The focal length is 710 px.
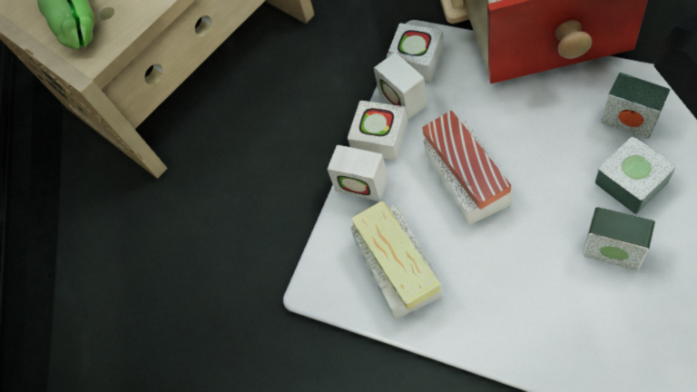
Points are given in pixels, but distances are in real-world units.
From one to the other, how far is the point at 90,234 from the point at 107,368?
11.5 cm

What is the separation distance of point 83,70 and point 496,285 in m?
0.320

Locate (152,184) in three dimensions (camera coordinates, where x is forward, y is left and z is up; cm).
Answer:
(59.0, 16.2, 0.9)

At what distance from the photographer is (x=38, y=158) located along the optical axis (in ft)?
2.049

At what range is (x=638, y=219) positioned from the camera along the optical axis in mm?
458

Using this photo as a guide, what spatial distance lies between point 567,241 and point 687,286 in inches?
3.18

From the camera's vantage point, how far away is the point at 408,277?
18.56 inches

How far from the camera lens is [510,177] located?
530 millimetres

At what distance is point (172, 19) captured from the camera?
0.511m

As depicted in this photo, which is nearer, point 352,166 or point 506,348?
point 506,348

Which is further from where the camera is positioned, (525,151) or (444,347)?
(525,151)

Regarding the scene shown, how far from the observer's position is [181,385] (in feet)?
1.659

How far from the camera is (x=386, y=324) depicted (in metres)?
0.494

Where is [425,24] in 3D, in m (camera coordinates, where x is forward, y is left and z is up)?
(0.611, -0.066, 0.147)

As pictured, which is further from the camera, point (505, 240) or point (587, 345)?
point (505, 240)

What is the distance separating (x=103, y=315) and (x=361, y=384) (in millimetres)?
207

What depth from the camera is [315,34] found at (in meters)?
0.635
